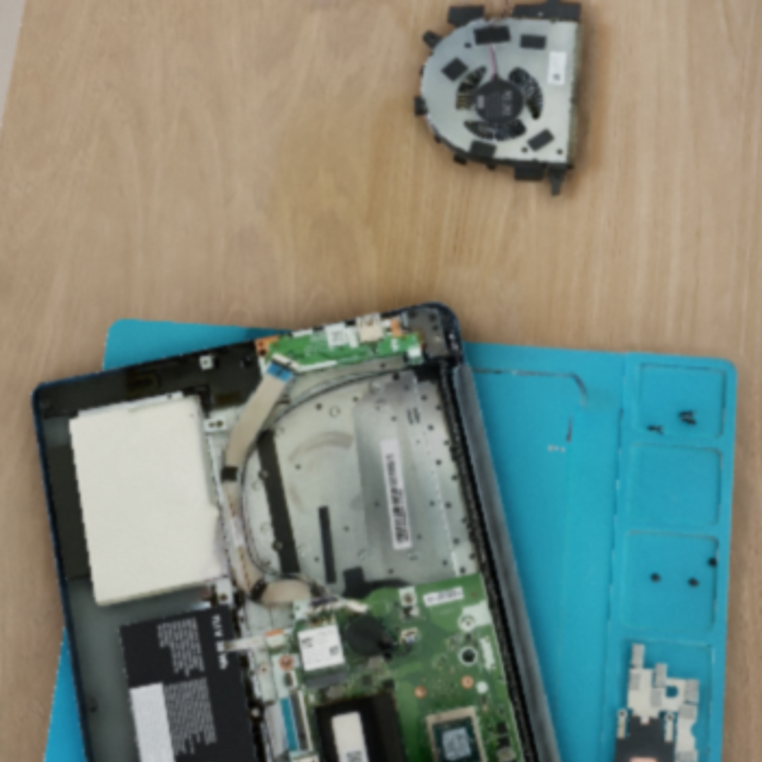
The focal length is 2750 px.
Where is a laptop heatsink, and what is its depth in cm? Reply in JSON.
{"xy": [648, 754], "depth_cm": 140.7}
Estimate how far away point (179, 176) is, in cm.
156.5
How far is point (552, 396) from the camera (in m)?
1.50
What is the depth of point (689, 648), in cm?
143.7
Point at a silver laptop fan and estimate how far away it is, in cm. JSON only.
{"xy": [493, 94], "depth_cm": 157.3}
